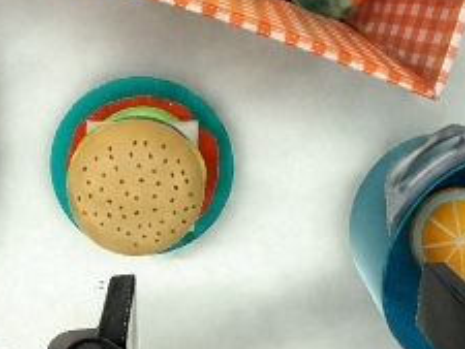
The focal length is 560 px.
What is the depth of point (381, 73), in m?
0.195
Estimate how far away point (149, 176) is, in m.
0.244
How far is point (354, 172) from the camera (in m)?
0.308
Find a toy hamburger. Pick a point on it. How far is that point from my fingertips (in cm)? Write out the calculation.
Where the fingertips would meet: at (277, 279), depth ≈ 17.1 cm
Toy hamburger: at (127, 164), depth ≈ 24.3 cm
Ahead = object depth - fingertip depth = 24.3 - 17.1 = 7.2 cm
Right of the fingertips ≈ -5.2 cm
Down from the fingertips ≈ -4.1 cm
Total distance = sqrt(ahead^2 + right^2 + down^2) = sqrt(7.2^2 + (-5.2)^2 + (-4.1)^2) = 9.8 cm
